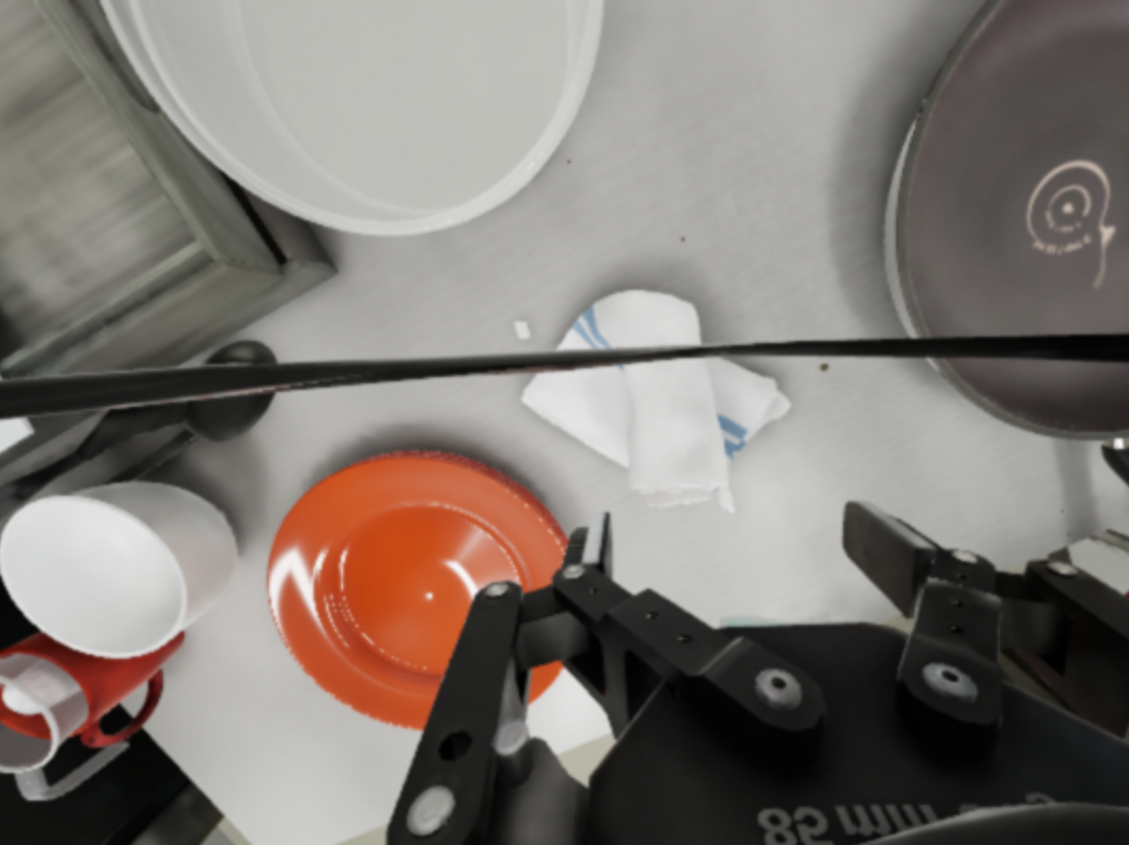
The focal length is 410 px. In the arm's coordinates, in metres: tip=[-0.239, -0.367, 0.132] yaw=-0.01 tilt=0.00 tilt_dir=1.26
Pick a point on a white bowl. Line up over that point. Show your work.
White bowl: pixel (170, 549)
Spot straight below the gripper: (689, 458)
Gap right in the image ≈ -0.358 m
Gap up in the image ≈ -0.059 m
Image right, in the arm's axes = (cos(yaw), sin(yaw)) = (cos(-0.01), sin(-0.01)) = (1.000, -0.010)
Image up, in the arm's axes = (-sin(yaw), cos(yaw)) = (0.010, 1.000)
Move = gap right × image right + gap up × image up = -0.358 × (1.000, -0.010) + (-0.059) × (0.010, 1.000) = (-0.359, -0.055) m
Goal = tip + move = (-0.239, -0.367) + (-0.359, -0.055) = (-0.598, -0.422) m
Distance to move = √((-0.359)² + (-0.055)²) = 0.363 m
Lined up to begin with (within 0.02 m)? 0.363 ≥ 0.02, so no
